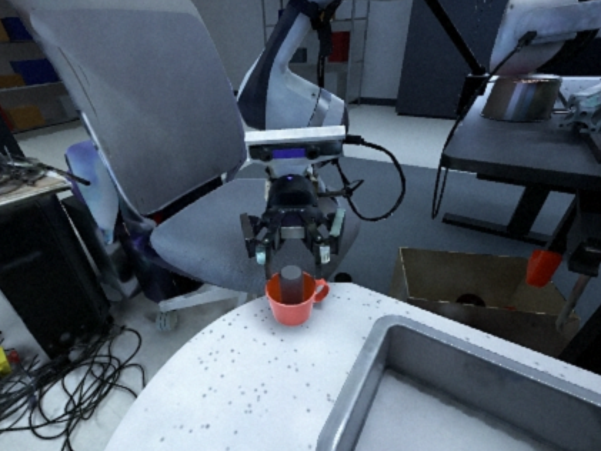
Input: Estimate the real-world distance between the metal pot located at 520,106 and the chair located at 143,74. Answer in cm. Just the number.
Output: 74.7
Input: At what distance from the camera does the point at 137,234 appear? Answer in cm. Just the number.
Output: 71.3
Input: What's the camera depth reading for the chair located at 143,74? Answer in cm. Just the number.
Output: 67.0
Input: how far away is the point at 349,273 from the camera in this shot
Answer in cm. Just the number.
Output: 122.2
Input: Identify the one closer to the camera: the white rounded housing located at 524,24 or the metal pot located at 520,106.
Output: white rounded housing
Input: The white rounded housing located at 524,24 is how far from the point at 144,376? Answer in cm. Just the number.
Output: 113.1
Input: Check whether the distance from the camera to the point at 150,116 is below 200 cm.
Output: yes
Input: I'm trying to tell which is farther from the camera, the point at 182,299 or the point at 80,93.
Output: point at 182,299
